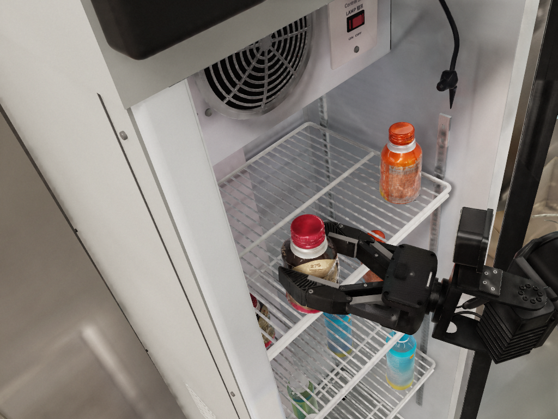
Estimate the distance from the camera to the surface at [192, 72]. Roughly is fine. Don't use digits.
Answer: thirty-two centimetres
Estimate the distance from the camera to the orange capped bottle at [396, 174]. Roughly is fine. Don't use digits.
Answer: seventy-seven centimetres
Estimate the distance from the camera to the surface at [252, 42]. Roughly is fine. Don't use digits.
Answer: thirty-four centimetres
